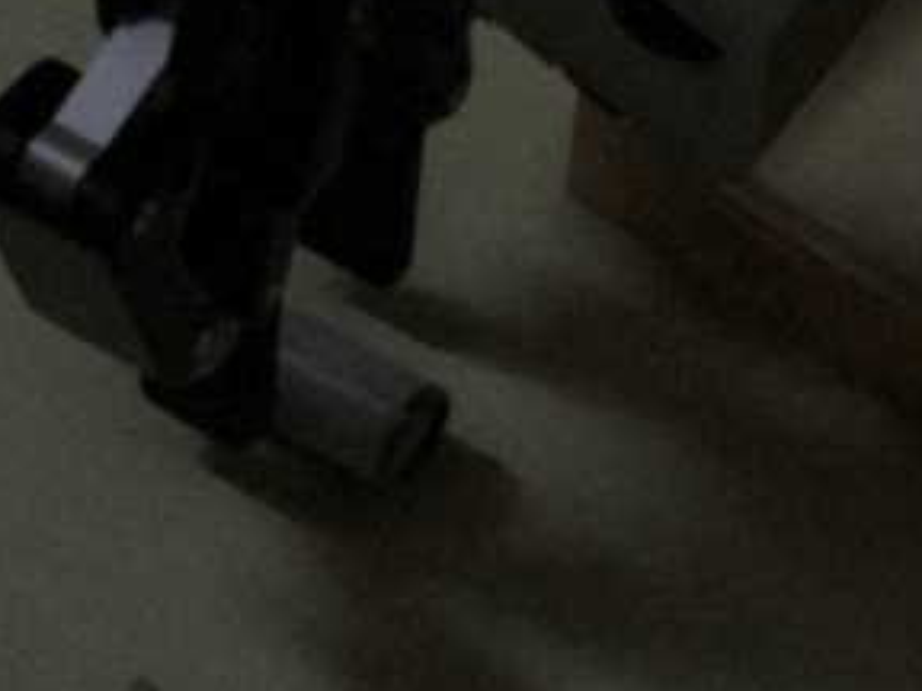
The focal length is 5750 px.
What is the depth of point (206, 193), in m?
0.849
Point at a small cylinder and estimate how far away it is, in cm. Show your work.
Pixel: (350, 423)
Opposite edges: (318, 450), (371, 352)
Size in pixels = √((371 - 318)² + (450 - 352)²) = 111 px
Real size ≈ 1.8 cm
Depth = focal length × real size / size in pixels = 5750 × 1.8 / 111 = 93.2 cm
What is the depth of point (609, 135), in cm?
93.1
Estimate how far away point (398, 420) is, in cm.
89.4
